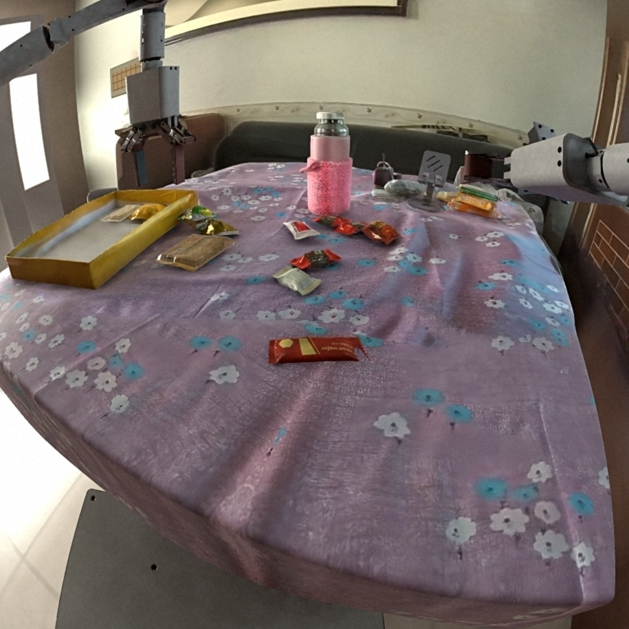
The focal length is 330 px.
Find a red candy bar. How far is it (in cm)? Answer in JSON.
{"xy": [316, 344], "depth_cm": 28.8}
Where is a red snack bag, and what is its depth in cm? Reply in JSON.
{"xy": [377, 230], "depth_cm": 48.3}
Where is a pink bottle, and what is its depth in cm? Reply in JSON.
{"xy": [322, 200], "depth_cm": 54.9}
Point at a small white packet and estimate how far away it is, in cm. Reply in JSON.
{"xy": [301, 285], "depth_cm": 36.5}
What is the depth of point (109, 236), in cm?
47.2
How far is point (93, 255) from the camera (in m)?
0.414
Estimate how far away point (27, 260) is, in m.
0.325
